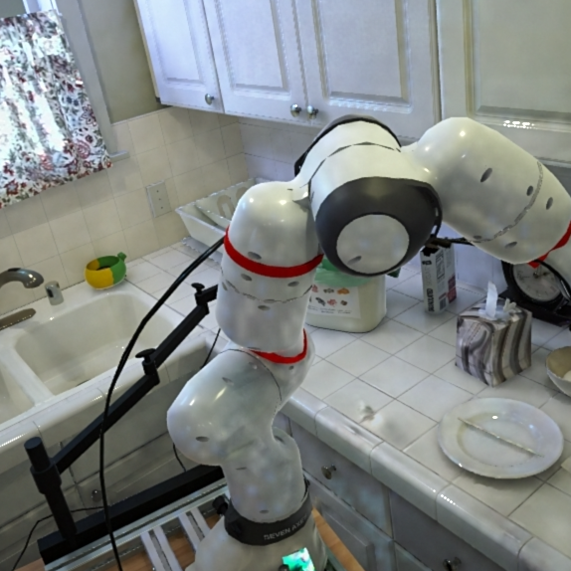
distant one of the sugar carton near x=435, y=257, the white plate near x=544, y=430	sugar carton
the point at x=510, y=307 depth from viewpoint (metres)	1.3
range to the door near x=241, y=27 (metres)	1.5
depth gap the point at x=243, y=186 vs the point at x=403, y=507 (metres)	1.1
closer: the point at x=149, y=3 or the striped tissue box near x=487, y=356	striped tissue box near x=487, y=356
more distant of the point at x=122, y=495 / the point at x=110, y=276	point at x=110, y=276
